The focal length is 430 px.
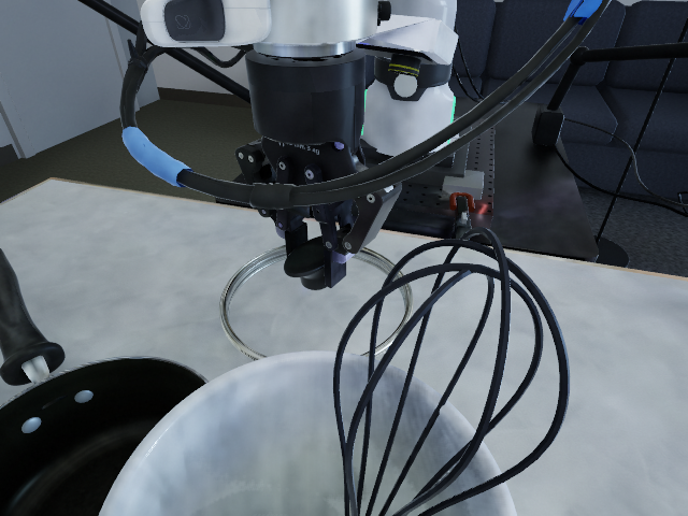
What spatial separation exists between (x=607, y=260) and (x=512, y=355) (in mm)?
1658

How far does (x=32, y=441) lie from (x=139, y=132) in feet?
0.754

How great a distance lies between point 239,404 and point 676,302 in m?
0.507

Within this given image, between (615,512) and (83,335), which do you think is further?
(83,335)

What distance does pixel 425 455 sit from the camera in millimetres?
170

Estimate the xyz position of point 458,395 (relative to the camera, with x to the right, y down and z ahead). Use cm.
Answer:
(9.9, 11.9, 37.2)

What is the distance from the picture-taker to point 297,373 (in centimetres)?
17.1

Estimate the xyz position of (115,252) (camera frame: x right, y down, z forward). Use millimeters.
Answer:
(-291, -8, 546)

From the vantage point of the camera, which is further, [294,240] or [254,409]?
[294,240]

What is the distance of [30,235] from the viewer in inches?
22.68

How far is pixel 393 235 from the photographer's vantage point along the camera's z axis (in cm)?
57.9

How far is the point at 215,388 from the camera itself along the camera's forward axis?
0.157 metres

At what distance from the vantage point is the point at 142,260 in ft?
1.743

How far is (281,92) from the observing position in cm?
24.8

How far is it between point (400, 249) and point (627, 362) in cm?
26.7

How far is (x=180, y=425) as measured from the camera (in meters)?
0.148

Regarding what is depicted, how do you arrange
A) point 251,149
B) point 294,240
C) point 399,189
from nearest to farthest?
point 399,189, point 251,149, point 294,240
